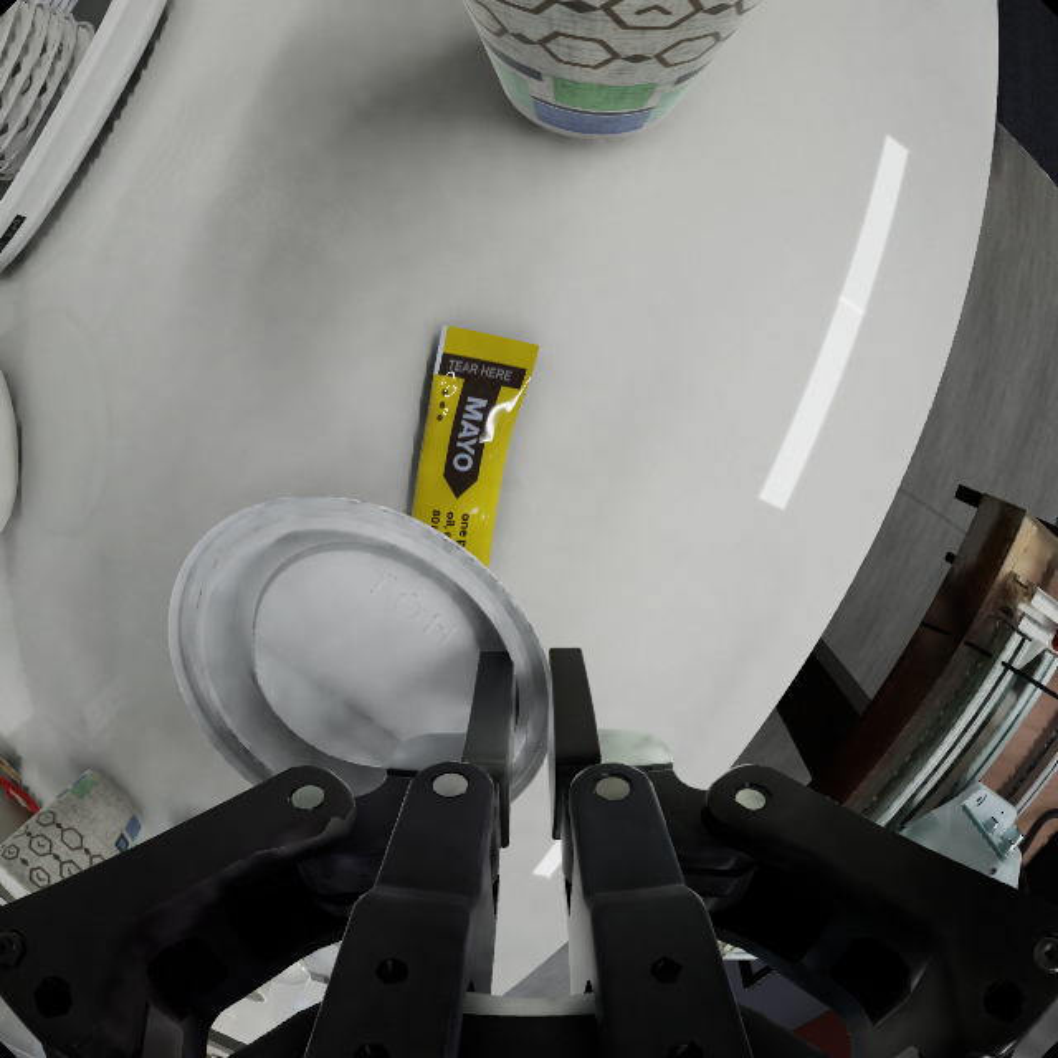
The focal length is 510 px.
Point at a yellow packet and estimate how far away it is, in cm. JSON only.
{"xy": [457, 463], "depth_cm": 15.4}
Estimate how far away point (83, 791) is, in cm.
21.5
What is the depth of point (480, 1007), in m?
0.032
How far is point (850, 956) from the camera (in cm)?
4.2
